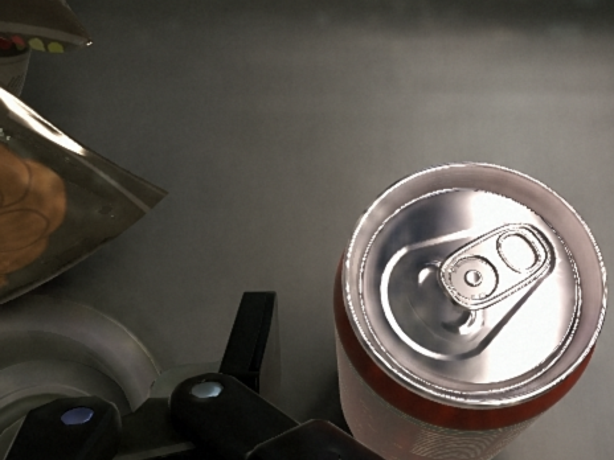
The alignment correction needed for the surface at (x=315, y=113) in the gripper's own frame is 3.8 centimeters left and 2.0 centimeters up.
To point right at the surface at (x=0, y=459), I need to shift 16.0 centimeters left and 10.3 centimeters down.
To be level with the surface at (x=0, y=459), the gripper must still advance 8.1 centimeters.
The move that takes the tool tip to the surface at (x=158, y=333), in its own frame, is 9.2 centimeters left, 4.5 centimeters down and 7.3 centimeters forward.
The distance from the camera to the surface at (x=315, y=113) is 28.6 centimeters.
